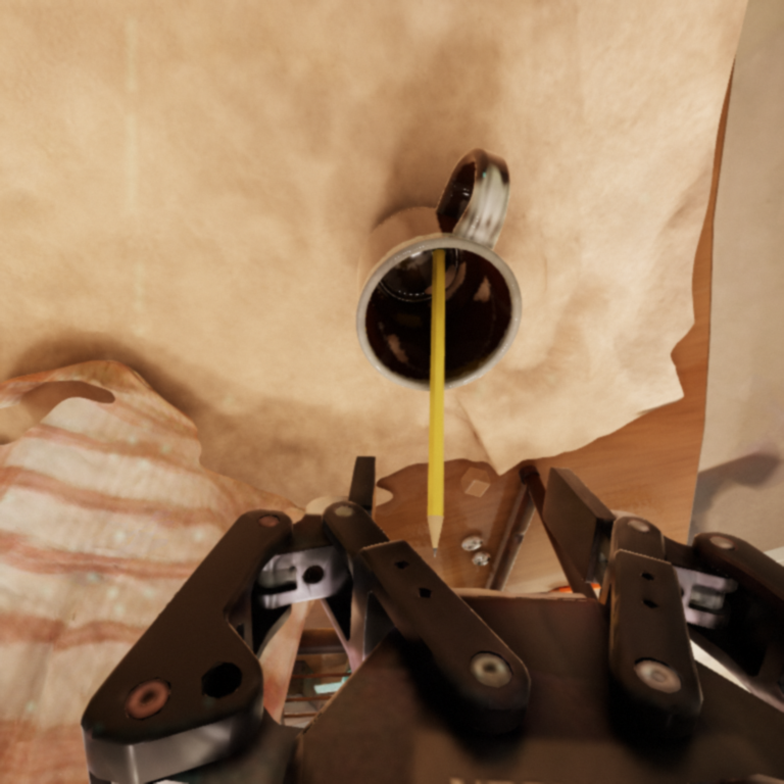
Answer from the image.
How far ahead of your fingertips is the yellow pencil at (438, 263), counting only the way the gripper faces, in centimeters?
about 10 cm

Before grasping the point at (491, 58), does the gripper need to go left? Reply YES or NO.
NO

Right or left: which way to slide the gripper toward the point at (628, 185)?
right

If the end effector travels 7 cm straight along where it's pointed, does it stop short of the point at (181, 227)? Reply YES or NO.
YES

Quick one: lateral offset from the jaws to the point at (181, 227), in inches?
left: 6 in

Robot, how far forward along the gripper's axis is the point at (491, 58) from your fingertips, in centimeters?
about 10 cm

